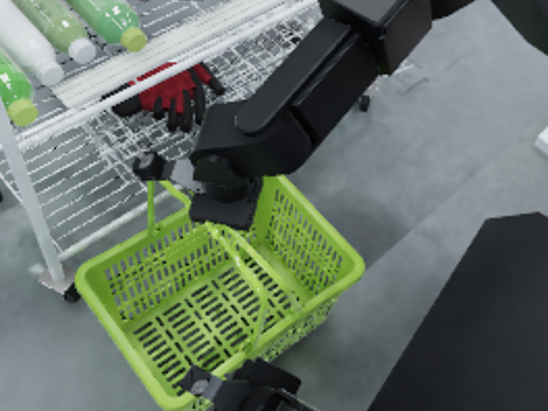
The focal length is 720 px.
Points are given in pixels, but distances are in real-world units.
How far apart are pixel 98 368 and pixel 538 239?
0.70 metres

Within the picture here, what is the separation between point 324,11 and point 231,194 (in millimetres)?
220

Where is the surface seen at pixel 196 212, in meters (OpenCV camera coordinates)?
(-0.083, 0.007, 0.808)

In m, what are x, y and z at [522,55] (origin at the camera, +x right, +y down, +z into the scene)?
(0.583, -0.352, 1.626)

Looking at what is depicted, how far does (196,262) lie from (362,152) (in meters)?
0.42

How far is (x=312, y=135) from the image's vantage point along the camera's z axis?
73.8 cm

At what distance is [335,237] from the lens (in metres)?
1.11

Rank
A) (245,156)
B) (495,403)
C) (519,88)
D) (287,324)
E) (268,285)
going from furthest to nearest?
(519,88) > (268,285) > (287,324) > (495,403) > (245,156)

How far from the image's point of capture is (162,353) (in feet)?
3.94

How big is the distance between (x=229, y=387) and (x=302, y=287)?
1.449 ft

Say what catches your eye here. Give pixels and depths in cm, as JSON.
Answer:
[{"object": "green bottle", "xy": [106, 17], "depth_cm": 101.0}, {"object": "green basket", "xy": [349, 272], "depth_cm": 111.2}, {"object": "white grooved strip", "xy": [162, 46], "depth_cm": 105.1}]

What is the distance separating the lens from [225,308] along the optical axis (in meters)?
1.24

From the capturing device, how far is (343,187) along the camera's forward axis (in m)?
1.39

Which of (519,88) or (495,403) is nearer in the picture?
(495,403)

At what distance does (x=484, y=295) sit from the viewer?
3.247 ft

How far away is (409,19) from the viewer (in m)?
0.71

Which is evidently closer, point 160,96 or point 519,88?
point 160,96

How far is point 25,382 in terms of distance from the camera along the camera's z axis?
1171 mm
